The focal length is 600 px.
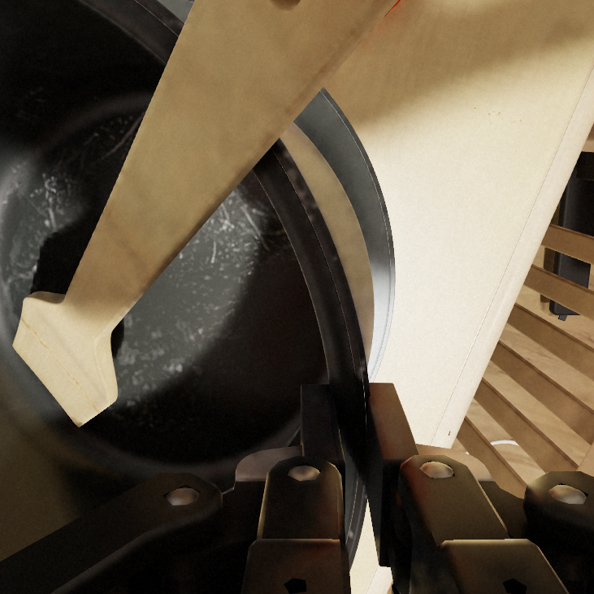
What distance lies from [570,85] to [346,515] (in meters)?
0.42

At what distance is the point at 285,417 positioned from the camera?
0.29 m

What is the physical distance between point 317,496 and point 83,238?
0.24 m

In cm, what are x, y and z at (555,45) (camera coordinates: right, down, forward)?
(19.0, -18.4, 44.2)

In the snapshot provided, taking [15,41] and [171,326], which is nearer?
[15,41]

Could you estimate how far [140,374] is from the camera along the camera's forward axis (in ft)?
1.00

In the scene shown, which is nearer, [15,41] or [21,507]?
[15,41]

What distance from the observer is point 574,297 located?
557 mm

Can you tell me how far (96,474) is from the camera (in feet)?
1.02

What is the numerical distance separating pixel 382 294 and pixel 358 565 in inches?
14.53

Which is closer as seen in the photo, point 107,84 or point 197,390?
point 107,84

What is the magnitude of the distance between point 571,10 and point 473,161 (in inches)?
4.90

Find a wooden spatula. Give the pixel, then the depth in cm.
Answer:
(158, 201), 14.0 cm

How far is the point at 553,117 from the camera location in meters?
0.46

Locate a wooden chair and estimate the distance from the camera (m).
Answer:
[499, 405], 0.620 m

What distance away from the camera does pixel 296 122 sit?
0.25 meters

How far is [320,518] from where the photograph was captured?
82 mm

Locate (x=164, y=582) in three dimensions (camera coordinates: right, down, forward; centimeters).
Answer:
(-2.0, 4.2, 8.8)

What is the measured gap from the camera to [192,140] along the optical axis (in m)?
0.12
